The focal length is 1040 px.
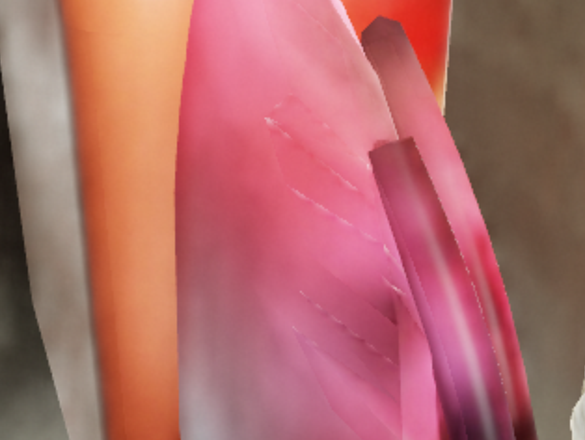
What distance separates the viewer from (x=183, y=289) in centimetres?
12.0

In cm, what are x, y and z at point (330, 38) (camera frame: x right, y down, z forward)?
(0.4, -1.7, 10.0)

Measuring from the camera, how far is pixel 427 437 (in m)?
0.101

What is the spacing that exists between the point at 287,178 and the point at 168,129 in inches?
0.80

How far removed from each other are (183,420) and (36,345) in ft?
0.462

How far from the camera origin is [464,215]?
0.112 meters

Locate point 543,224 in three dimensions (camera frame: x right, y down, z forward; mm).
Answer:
(39, 1, 162)

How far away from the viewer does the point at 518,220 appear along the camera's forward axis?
170mm

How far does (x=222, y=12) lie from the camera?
0.346ft

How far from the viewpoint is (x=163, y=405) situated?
5.05 inches

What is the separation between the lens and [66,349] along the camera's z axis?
171 millimetres

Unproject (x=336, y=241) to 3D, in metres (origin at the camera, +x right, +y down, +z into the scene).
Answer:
(0.004, 0.002, 0.097)

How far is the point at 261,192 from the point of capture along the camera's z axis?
0.334ft

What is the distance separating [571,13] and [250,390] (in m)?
0.072

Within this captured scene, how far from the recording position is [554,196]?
6.20 inches
